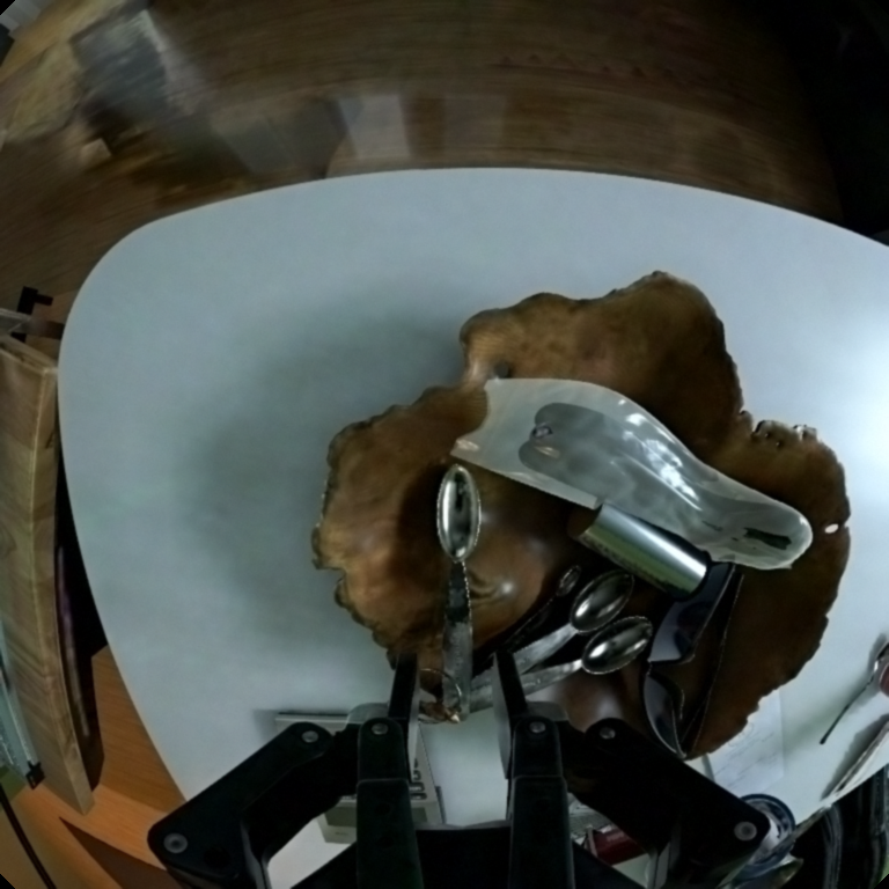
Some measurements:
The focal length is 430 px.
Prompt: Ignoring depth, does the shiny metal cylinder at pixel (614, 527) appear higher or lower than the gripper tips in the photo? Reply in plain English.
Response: In the photo, the shiny metal cylinder at pixel (614, 527) appears higher than the gripper tips.

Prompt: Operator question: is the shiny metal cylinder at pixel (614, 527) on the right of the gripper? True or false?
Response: True.

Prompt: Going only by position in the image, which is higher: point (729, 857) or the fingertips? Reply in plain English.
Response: The fingertips are higher in the image.

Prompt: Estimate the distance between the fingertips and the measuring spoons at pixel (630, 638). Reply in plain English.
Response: Right now, the measuring spoons at pixel (630, 638) is 0.135 meters from the gripper tips.

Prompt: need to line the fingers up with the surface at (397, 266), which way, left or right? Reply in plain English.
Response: To bring the tool in line with the surface at (397, 266), nudge it left.

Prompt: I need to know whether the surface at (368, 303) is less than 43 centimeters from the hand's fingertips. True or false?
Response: True.

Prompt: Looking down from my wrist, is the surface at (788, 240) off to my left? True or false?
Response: False.

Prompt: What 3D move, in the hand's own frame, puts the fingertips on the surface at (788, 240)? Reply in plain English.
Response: Measured from the fingertips in the gripper's own frame, the surface at (788, 240) lies 0.235 meters right, 0.216 meters up and 0.089 meters forward.

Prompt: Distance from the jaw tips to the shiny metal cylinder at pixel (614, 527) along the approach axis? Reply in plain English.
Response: Projected onto the approach axis, the distance from the fingertips to the shiny metal cylinder at pixel (614, 527) comes to 0.047 meters.

